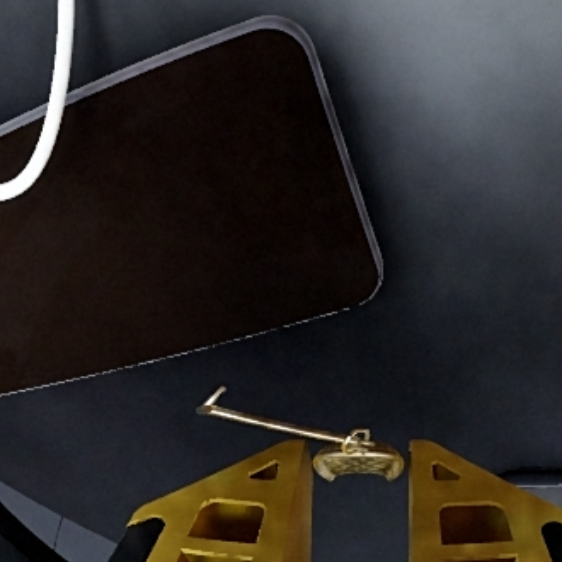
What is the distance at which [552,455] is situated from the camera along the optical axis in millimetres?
203

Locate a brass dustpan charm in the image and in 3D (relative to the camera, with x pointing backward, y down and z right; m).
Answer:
[327,462], at (-0.109, 0.037, 0.008)

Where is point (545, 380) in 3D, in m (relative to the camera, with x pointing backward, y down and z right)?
(-0.176, 0.037, 0.089)

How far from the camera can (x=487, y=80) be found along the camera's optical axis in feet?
0.384

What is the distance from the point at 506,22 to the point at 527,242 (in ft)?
0.203

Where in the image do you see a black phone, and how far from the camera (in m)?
(167, 164), 0.121 m

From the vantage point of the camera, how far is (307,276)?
137 millimetres

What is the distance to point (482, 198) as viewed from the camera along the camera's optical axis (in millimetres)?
135

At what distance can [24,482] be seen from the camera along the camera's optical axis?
223 mm

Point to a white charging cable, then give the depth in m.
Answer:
[67,14], 0.097 m

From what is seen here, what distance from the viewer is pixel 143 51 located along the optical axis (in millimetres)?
117

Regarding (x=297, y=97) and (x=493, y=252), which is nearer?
(x=297, y=97)

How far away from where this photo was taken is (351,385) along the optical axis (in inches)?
6.92

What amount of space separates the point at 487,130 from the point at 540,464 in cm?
15.1

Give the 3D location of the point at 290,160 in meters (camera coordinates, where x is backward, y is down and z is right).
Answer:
(-0.120, -0.026, 0.002)

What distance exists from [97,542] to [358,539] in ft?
4.971

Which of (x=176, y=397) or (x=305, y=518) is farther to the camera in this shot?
(x=176, y=397)

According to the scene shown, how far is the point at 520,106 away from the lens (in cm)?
12.0

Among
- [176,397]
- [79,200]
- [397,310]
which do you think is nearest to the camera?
[79,200]
